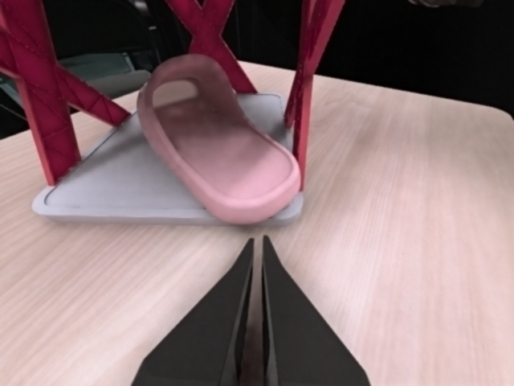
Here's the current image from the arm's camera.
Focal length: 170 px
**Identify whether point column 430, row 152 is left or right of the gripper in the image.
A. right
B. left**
A. right

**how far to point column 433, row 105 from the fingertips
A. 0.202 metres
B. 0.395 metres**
B. 0.395 metres

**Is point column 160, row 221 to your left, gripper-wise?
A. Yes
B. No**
A. Yes

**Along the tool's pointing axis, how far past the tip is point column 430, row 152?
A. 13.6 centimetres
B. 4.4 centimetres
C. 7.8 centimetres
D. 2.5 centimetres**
A. 13.6 centimetres

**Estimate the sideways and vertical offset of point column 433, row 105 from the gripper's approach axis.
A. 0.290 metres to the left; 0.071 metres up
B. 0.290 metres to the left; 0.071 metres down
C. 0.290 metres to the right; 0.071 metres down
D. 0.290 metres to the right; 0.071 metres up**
D. 0.290 metres to the right; 0.071 metres up

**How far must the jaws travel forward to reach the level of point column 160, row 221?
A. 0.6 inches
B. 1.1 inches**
B. 1.1 inches

